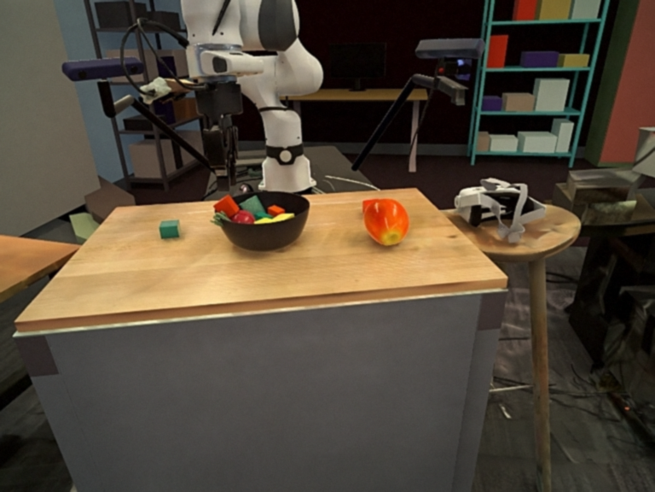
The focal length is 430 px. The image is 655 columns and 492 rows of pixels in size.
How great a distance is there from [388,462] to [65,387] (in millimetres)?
559

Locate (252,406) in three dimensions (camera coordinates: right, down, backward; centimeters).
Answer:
(-12.1, 25.8, -69.7)

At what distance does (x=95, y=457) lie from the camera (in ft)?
2.292

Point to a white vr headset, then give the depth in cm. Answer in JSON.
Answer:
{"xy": [505, 194], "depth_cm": 111.8}

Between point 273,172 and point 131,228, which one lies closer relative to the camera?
point 131,228

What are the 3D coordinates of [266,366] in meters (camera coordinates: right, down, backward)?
(-0.094, 0.185, -0.666)

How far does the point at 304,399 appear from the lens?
705 millimetres

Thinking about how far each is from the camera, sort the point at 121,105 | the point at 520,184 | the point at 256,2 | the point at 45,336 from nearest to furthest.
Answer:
the point at 45,336
the point at 256,2
the point at 520,184
the point at 121,105

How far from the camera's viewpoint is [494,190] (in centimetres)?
112.8

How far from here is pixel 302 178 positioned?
53.12 inches

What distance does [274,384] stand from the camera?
2.244 feet

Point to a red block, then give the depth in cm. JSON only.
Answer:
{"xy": [227, 202], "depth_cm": 75.5}

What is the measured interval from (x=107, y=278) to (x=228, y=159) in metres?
0.271

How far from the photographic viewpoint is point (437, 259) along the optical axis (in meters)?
0.722

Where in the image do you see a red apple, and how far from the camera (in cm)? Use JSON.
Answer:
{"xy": [392, 224], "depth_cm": 73.8}

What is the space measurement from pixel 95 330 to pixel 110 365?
0.063 m

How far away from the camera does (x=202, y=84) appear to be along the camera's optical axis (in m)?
0.678

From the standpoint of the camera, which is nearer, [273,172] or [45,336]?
[45,336]

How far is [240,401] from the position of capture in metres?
0.689
